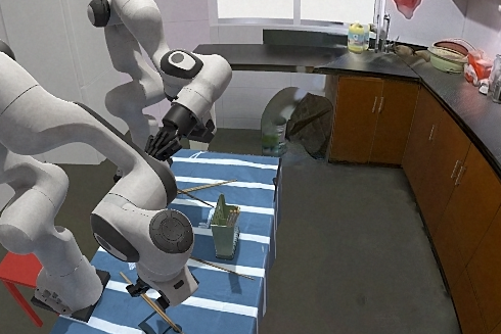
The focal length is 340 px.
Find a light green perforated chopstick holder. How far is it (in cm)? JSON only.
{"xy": [218, 231], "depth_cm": 93.9}
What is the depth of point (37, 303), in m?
0.883
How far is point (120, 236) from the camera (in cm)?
51.2
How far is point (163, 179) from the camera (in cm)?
57.5
